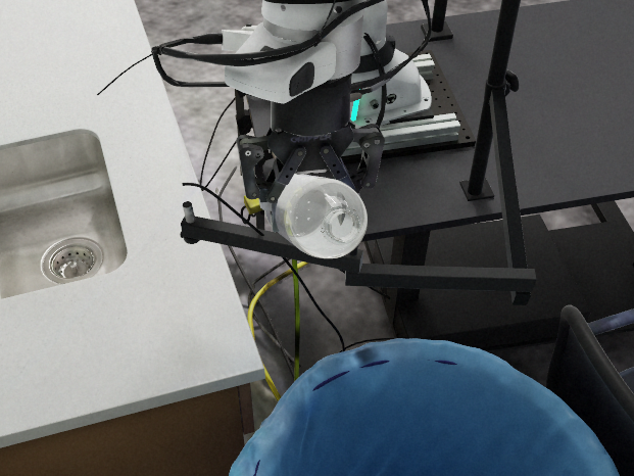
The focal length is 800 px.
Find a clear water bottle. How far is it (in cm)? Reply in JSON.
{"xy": [331, 211], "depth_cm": 65.1}
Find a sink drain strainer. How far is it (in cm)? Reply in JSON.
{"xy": [71, 273], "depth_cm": 154.2}
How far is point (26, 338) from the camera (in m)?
1.22
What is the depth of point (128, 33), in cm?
171.9
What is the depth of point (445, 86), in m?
1.68
